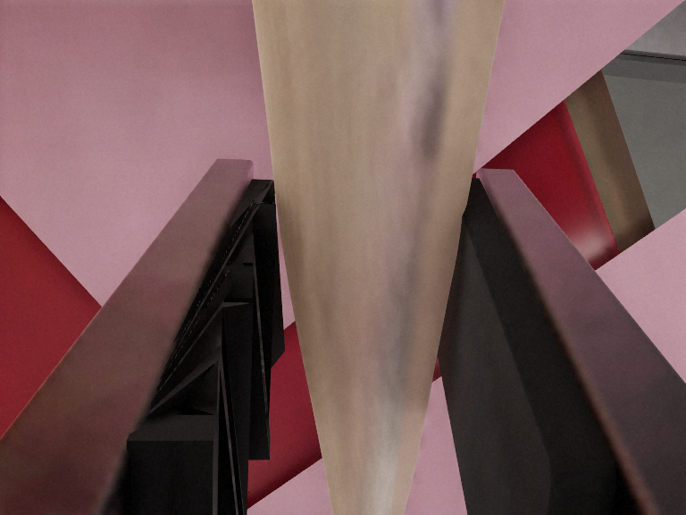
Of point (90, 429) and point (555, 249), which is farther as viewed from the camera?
point (555, 249)

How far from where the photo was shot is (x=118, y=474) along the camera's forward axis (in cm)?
3.6

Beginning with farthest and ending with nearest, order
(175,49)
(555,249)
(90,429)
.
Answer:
(175,49) → (555,249) → (90,429)

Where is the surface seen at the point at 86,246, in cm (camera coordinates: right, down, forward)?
(-4.7, -0.2, 14.5)

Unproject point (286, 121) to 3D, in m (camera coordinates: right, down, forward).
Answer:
(-0.005, -0.012, 0.068)

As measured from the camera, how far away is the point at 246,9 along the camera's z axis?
138 millimetres

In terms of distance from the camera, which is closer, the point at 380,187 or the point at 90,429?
the point at 90,429

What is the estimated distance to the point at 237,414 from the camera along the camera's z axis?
0.055 m

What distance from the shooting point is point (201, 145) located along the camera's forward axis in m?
0.142

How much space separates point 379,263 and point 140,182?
0.087 meters

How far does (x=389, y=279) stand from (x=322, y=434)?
0.017m

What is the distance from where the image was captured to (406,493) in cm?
7.5

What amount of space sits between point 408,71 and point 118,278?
9.7 cm

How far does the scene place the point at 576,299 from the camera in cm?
5.4

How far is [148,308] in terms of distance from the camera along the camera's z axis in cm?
5.0

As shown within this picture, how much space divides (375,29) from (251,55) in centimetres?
8.1

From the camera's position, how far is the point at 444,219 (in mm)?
68

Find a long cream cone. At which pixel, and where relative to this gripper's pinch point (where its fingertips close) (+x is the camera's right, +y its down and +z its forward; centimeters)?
[415,110], offset (0.4, -1.2, -2.1)
